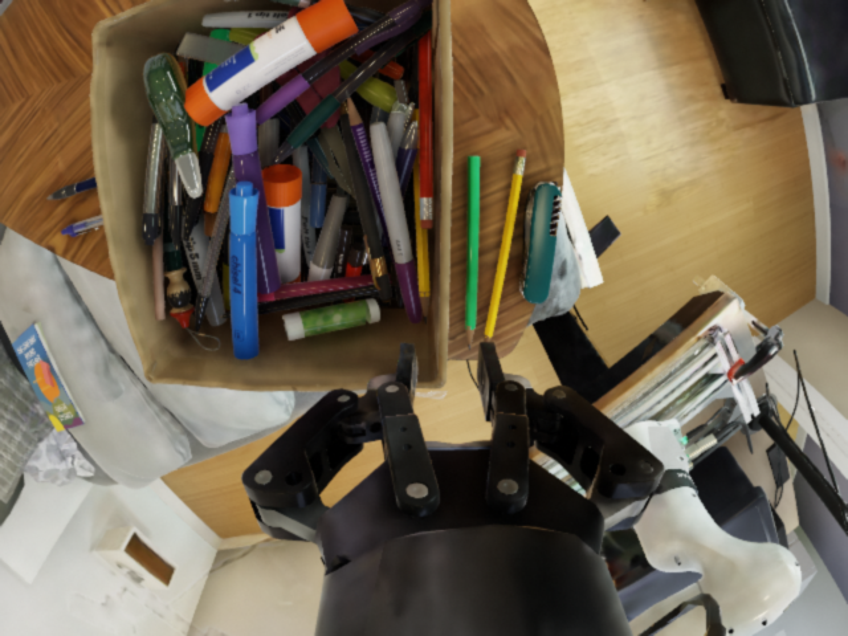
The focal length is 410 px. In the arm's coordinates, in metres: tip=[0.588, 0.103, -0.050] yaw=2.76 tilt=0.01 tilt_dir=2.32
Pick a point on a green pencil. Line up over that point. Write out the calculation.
Green pencil: pixel (471, 308)
Where the gripper would land: (445, 345)
Error right in the picture ≈ 0.026 m
Error up in the picture ≈ -0.021 m (measured in the arm's xy plane; from this camera angle, the point appears above the landing spot)
Picture right, in the arm's axes = (cos(yaw), sin(yaw)) = (cos(2.76), sin(2.76)) = (-0.928, 0.372)
Picture up, in the arm's axes = (-sin(yaw), cos(yaw)) = (-0.372, -0.928)
Move = error right × picture right + error up × picture up = 0.026 × (-0.928, 0.372) + (-0.021) × (-0.372, -0.928) = (-0.016, 0.029) m
Goal = tip + move = (0.588, 0.103) + (-0.016, 0.029) = (0.572, 0.132) m
Distance to move = √((-0.016)² + 0.029²) = 0.033 m
Lined up to begin with (within 0.02 m)? 0.033 ≥ 0.02, so no
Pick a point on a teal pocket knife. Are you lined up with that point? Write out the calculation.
Teal pocket knife: pixel (541, 199)
Where the gripper would land: (445, 345)
Error right in the picture ≈ 0.071 m
Error up in the picture ≈ 0.067 m
Picture right, in the arm's axes = (cos(yaw), sin(yaw)) = (cos(2.76), sin(2.76)) = (-0.928, 0.372)
Picture up, in the arm's axes = (-sin(yaw), cos(yaw)) = (-0.372, -0.928)
Move = error right × picture right + error up × picture up = 0.071 × (-0.928, 0.372) + 0.067 × (-0.372, -0.928) = (-0.091, -0.036) m
Goal = tip + move = (0.588, 0.103) + (-0.091, -0.036) = (0.497, 0.067) m
Distance to move = √((-0.091)² + (-0.036)²) = 0.098 m
Lined up (within 0.02 m)? 0.098 ≥ 0.02, so no
